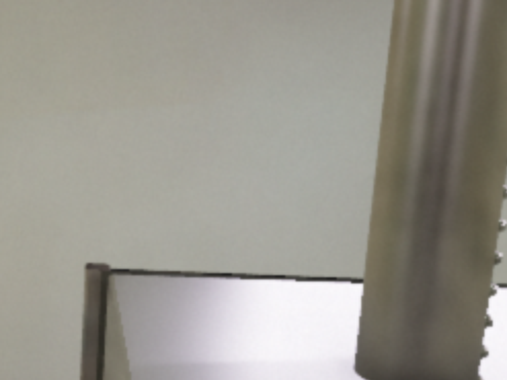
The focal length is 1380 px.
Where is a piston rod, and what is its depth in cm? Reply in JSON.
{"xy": [473, 38], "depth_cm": 24.4}
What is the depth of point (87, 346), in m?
0.35
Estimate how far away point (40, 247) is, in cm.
203.3
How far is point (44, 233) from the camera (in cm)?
202.6
